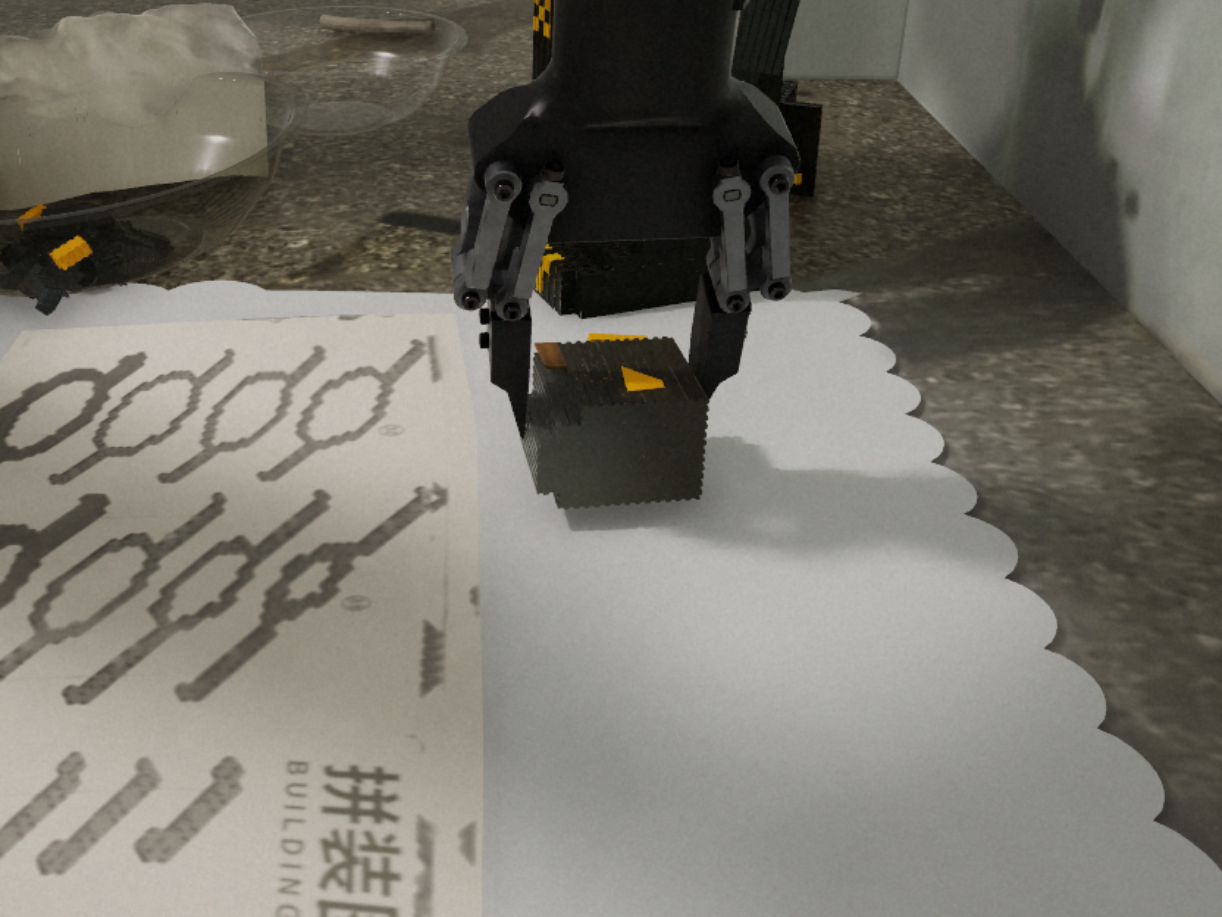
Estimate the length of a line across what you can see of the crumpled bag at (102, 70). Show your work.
True size ≈ 5.4 cm
Edges: (97, 11), (107, 118)
Apparent size = √((107 − 97)² + (118 − 11)²) = 107 px
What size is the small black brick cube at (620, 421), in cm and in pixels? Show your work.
True size ≈ 6.0 cm
Edges: (526, 421), (706, 421)
Apparent size = 706 − 526 = 180 px
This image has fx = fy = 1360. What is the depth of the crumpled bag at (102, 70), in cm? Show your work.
Depth = focal length × true size / apparent size = 1360 × 5.4 / 107 = 68.6 cm
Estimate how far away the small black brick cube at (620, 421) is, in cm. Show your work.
Depth = focal length × true size / apparent size = 1360 × 6.0 / 180 = 45.3 cm
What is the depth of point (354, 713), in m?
0.368
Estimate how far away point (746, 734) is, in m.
0.369
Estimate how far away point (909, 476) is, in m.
0.489
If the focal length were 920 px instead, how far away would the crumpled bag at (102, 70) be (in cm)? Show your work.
Depth = focal length × true size / apparent size = 920 × 5.4 / 107 = 46.4 cm
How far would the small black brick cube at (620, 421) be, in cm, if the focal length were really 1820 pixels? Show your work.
Depth = focal length × true size / apparent size = 1820 × 6.0 / 180 = 60.7 cm
